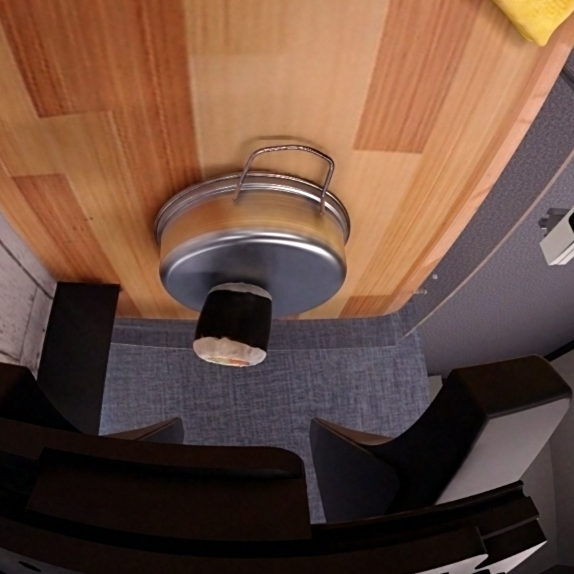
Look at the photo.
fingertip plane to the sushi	2.1 centimetres
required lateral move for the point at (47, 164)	left
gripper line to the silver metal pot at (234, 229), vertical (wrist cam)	up 7.9 centimetres
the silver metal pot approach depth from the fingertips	2.6 centimetres
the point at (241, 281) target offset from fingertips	left 0.3 centimetres, up 4.9 centimetres, forward 4.1 centimetres
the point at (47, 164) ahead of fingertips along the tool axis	3.9 centimetres
